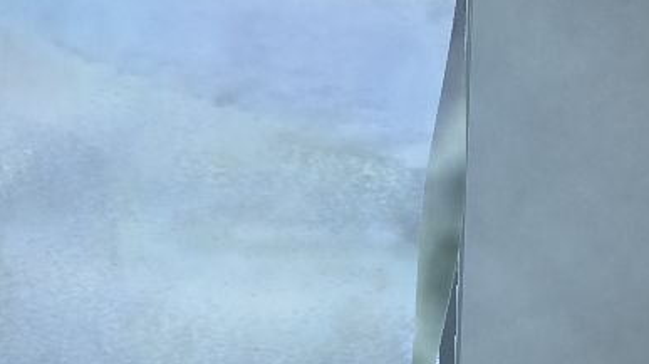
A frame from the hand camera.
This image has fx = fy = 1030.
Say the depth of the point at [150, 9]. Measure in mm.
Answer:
124 millimeters
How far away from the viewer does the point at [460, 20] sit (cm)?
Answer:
12.3 centimeters
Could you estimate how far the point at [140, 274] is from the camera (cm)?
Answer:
13.5 centimeters
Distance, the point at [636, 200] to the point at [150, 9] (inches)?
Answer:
8.6 inches
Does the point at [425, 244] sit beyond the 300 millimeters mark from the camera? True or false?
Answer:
false
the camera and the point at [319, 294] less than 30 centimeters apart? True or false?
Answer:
true
